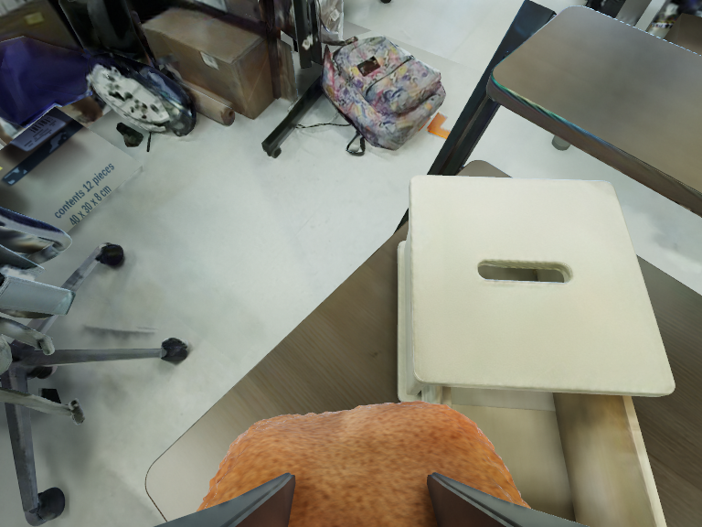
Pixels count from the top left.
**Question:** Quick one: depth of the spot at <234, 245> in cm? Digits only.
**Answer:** 122.5

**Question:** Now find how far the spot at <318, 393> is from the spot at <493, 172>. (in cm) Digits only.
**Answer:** 30.0

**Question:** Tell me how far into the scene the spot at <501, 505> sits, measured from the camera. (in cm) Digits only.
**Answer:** 6.5

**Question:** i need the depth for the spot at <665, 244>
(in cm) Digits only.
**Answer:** 119.6

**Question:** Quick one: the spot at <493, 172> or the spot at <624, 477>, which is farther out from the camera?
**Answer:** spot at <493, 172>

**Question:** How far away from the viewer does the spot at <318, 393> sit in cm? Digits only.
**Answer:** 32.3

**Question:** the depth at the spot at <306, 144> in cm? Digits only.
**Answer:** 142.4

